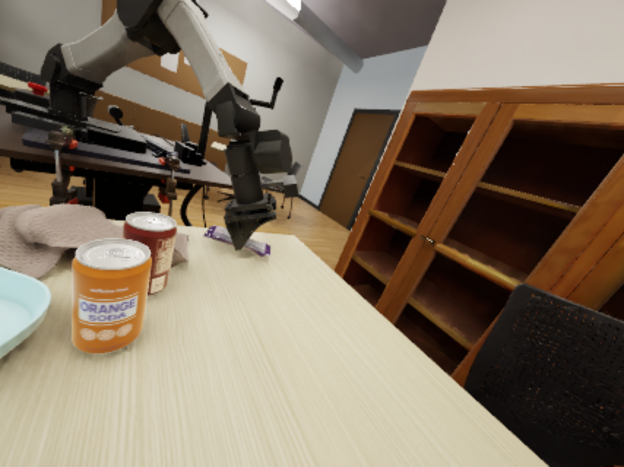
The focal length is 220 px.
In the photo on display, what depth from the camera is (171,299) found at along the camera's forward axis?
1.005 feet

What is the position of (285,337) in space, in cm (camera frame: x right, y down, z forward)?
(-4.1, 15.1, 32.1)

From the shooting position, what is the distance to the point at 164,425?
18.4 cm

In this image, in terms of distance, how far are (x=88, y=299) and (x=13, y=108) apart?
2.082 feet

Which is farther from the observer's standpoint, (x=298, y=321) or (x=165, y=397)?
(x=298, y=321)

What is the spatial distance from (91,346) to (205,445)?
0.140 metres

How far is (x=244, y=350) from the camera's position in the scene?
10.90 inches

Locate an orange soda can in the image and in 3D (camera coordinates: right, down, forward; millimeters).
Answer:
(95,311), at (-193, 70, 189)

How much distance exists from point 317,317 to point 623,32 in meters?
1.739

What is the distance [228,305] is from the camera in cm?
33.7

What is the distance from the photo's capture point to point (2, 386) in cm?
16.6

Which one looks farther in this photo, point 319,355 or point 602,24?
point 602,24

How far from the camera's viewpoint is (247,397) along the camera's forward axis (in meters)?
0.229

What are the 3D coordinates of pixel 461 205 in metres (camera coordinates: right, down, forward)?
(0.633, -0.122, 0.999)

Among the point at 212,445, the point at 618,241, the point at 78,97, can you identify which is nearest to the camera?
the point at 212,445

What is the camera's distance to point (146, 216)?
0.287m

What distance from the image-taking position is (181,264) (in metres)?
0.384

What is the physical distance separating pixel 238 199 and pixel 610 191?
1054 millimetres
